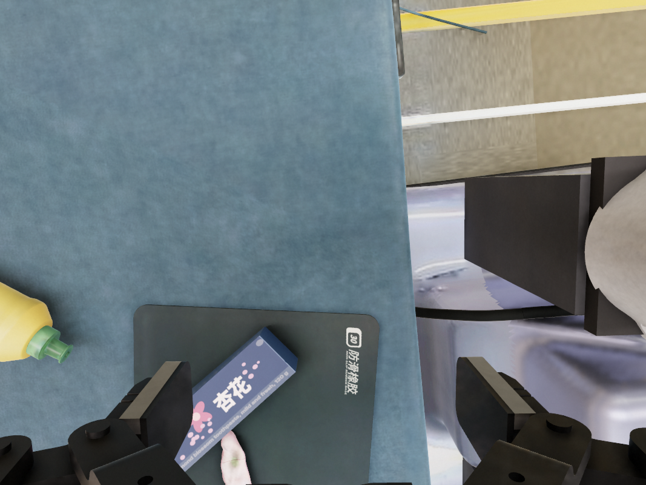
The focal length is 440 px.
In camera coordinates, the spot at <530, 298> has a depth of 70.0 centimeters.
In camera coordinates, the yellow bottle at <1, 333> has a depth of 38.2 centimeters.
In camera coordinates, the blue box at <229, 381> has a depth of 41.3 centimeters.
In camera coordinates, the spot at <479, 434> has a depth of 12.4 centimeters.
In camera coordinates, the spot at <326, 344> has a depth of 45.1 centimeters.
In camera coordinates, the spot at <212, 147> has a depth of 42.5 centimeters.
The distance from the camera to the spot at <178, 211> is 43.2 centimeters.
